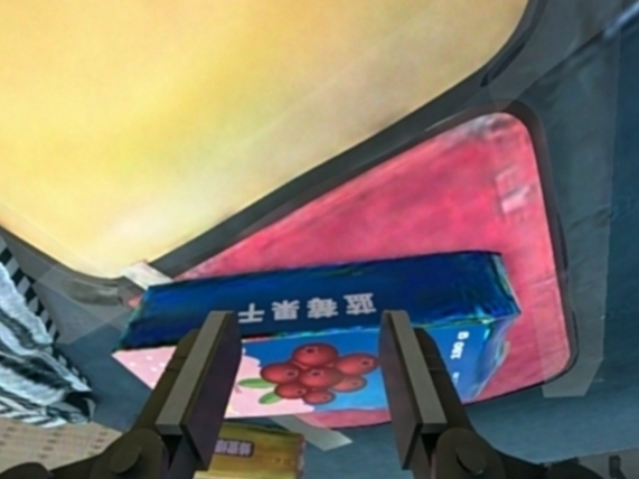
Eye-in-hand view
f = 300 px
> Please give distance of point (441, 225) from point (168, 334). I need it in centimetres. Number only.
17.3
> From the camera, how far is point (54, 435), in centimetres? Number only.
49.2
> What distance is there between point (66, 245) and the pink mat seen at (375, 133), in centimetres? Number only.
19.7
